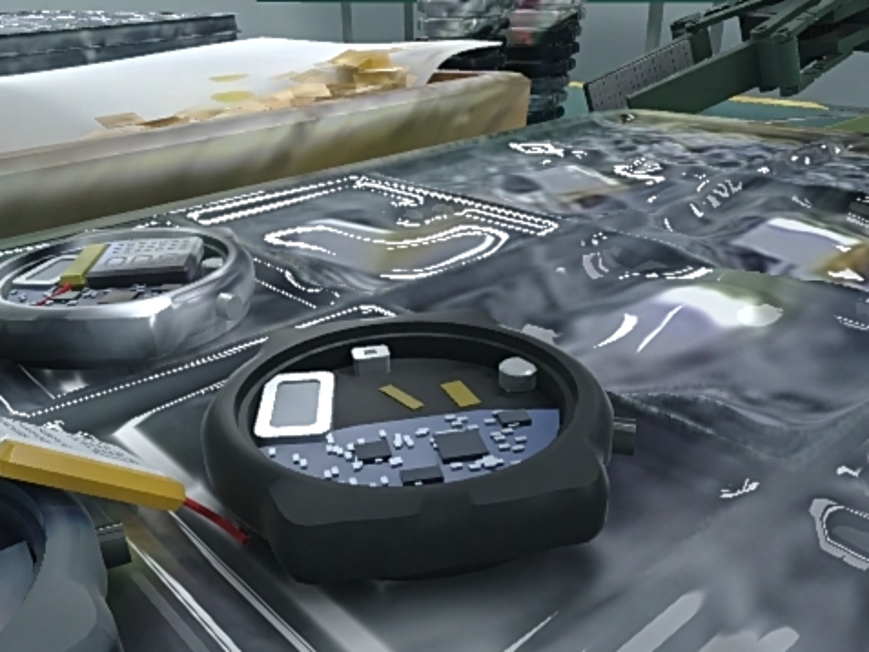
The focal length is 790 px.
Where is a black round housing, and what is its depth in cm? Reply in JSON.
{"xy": [337, 492], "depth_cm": 7.1}
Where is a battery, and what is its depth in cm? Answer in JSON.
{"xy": [137, 487], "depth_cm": 7.5}
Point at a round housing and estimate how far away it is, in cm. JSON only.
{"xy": [122, 279], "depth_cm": 12.8}
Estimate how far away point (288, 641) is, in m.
0.069
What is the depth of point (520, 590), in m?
0.073
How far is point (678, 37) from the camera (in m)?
0.493
